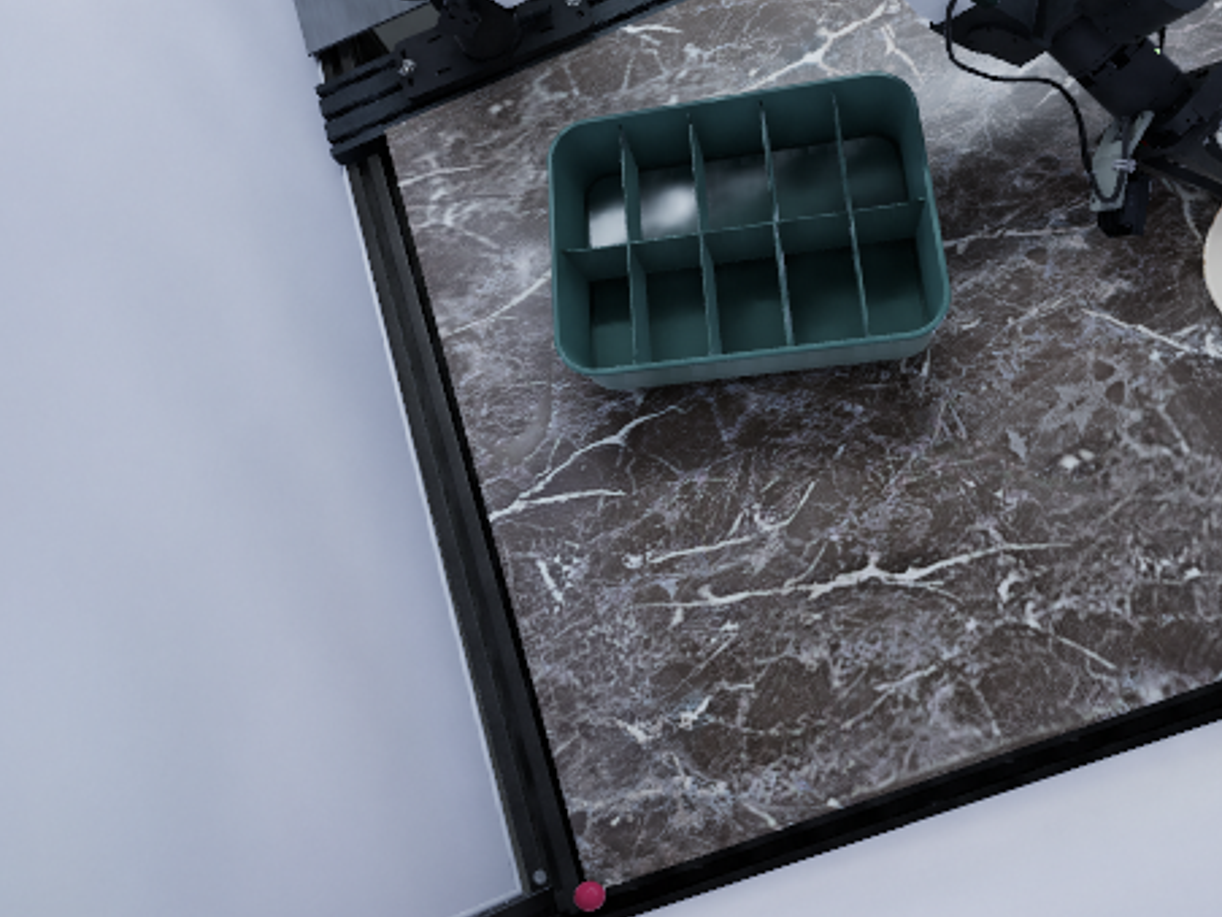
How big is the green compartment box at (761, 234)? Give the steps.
Real size ≈ 31.5 cm
Opposite edges: (551, 270), (934, 206)
Size in pixels = √((934 − 551)² + (270 − 206)²) = 388 px
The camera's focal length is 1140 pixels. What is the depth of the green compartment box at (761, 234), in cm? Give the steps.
Depth = focal length × real size / size in pixels = 1140 × 31.5 / 388 = 92.6 cm
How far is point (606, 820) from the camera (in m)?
0.87
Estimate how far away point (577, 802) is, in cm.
87.7
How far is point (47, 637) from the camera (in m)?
0.48
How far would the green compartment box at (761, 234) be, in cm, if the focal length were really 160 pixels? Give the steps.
Depth = focal length × real size / size in pixels = 160 × 31.5 / 388 = 13.0 cm
